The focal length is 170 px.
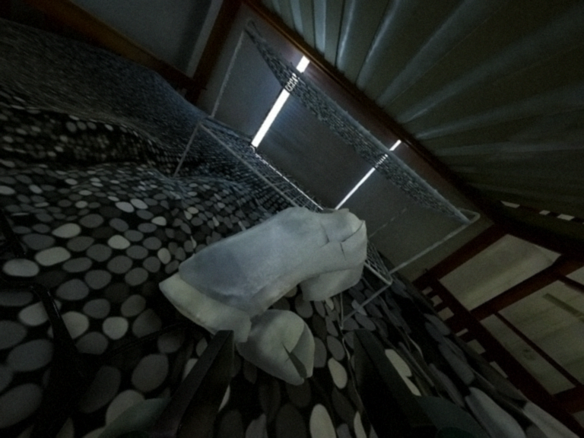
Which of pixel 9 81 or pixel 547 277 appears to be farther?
pixel 547 277

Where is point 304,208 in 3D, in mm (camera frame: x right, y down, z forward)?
(13, -11, 183)

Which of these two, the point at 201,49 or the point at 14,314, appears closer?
the point at 14,314

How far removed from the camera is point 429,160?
1011mm

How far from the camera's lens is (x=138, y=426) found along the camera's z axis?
42mm

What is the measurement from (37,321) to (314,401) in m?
0.305

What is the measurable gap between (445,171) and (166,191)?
52.87 inches

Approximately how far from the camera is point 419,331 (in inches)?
22.58

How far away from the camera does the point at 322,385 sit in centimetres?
26.5

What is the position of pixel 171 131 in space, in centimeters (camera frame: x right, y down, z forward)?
(-42.5, -31.0, 60.2)

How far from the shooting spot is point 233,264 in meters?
0.153

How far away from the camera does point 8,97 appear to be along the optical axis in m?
0.255

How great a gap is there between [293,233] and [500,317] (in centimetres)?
132.5

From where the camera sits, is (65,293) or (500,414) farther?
(500,414)

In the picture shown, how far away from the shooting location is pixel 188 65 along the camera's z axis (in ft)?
3.613

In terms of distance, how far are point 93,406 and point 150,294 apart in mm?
94

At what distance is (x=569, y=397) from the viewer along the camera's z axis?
0.587 meters

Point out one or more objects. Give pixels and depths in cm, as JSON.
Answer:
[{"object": "cream cloth", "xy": [272, 341], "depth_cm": 15.6}, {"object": "wire rack", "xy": [206, 125], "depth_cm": 40.3}, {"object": "wire shelf", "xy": [406, 168], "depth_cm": 30.8}, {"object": "black coat hanger", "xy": [62, 379], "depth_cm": 12.4}]
